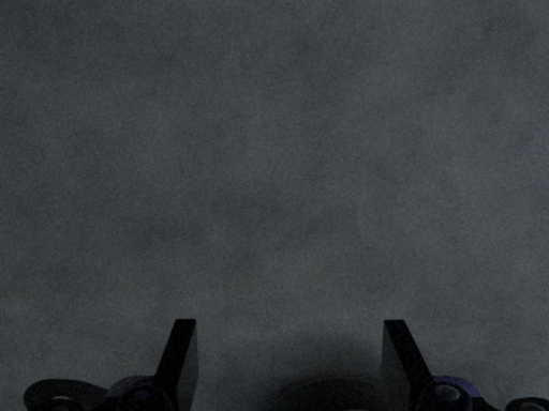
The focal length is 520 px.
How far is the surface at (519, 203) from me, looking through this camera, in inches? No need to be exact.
It's 17 inches away.

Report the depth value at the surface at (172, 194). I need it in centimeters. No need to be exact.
Depth: 43 centimeters.

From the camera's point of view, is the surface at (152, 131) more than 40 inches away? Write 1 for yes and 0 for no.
0

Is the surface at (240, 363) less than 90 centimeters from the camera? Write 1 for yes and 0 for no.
1

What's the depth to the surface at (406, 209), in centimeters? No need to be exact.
Roughly 43 centimeters.

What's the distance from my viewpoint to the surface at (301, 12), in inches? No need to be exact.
About 17 inches.

